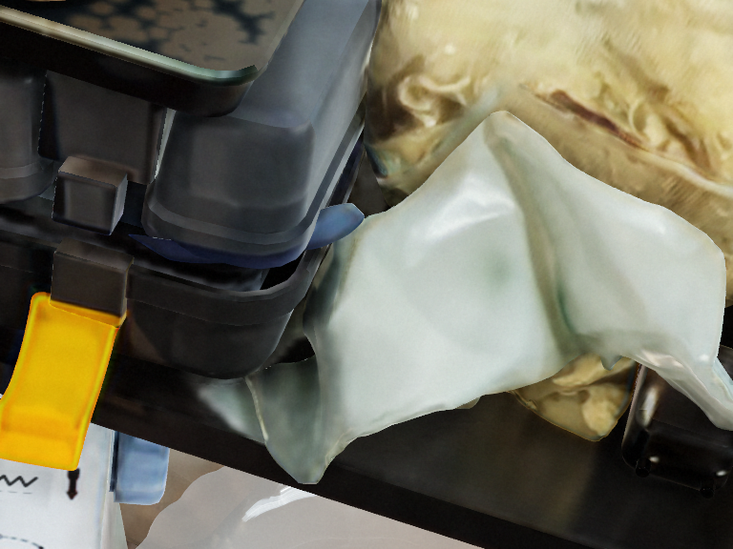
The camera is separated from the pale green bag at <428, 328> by 20.5 inches.
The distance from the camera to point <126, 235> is 21.0 inches.
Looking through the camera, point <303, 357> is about 22.5 inches away.
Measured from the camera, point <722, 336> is 24.2 inches away.
